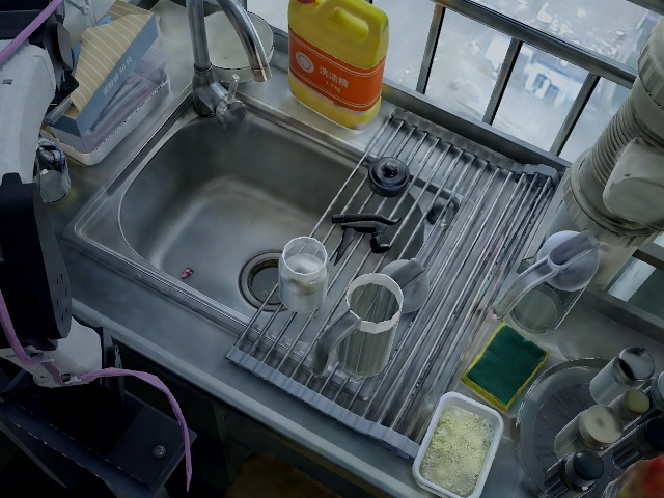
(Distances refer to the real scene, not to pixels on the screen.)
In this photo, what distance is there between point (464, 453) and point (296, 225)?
53.1 cm

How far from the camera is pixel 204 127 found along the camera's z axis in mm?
1205

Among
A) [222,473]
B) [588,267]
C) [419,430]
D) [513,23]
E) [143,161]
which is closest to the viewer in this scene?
[588,267]

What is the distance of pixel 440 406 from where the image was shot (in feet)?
3.005

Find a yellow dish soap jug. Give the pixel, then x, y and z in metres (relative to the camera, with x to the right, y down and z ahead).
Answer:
(359,30), at (0.037, -0.294, 1.037)

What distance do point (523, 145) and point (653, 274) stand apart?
29.6cm

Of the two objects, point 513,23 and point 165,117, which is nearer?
point 513,23

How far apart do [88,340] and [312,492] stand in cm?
58.4

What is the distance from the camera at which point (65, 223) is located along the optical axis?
1.070 metres

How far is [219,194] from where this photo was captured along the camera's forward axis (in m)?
1.317

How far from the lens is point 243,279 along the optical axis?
1.255m

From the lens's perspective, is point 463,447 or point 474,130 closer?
point 463,447

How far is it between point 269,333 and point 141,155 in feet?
1.118

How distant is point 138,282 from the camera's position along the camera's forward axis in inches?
40.63

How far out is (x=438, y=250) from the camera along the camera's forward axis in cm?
106.9

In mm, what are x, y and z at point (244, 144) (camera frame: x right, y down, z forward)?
(-142, -169, 1252)

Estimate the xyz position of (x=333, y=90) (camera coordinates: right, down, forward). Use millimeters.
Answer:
(2, -230, 1119)

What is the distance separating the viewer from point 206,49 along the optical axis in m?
1.082

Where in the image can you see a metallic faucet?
(210,89)
